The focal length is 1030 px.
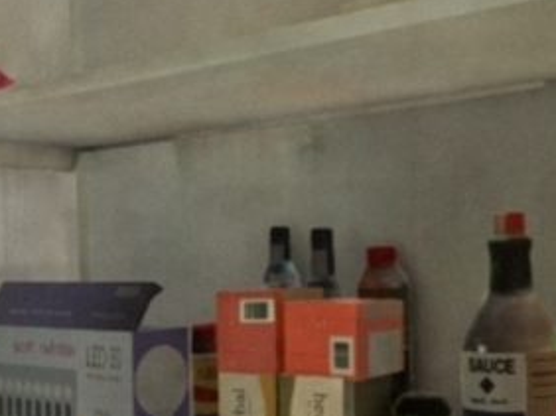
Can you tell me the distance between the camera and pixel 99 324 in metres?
1.048

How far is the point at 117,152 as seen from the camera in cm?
144.2

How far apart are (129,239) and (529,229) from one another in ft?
1.973

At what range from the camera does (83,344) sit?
3.471 ft

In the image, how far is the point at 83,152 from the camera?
1.480 m

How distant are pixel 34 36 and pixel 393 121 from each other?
1.911 feet

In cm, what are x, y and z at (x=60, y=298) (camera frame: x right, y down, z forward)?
(-23.4, 9.8, 111.5)

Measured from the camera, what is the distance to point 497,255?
870 mm

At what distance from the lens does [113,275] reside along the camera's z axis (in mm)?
1441

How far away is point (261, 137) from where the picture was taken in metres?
1.270

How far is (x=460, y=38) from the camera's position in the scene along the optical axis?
83.4cm

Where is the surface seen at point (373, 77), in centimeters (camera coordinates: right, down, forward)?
(9.2, -12.4, 99.2)
